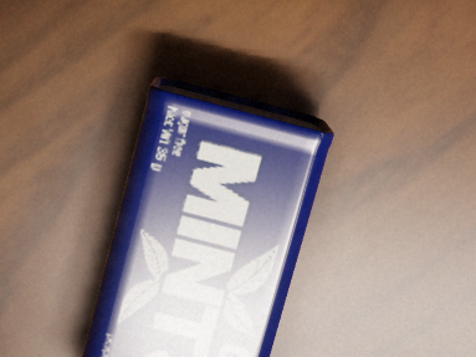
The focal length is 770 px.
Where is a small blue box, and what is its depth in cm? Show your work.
Position in the image: (214, 264)
Endpoints: (115, 224), (294, 269)
Span in the image = sqrt((294 - 115)^2 + (269 - 224)^2) = 185 px
Real span: about 3.9 cm
Distance = focal length * real span / span in the image = 770 * 3.9 / 185 = 16.2 cm
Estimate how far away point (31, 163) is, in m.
0.184
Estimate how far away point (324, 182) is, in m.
0.183
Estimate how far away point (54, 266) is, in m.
0.187
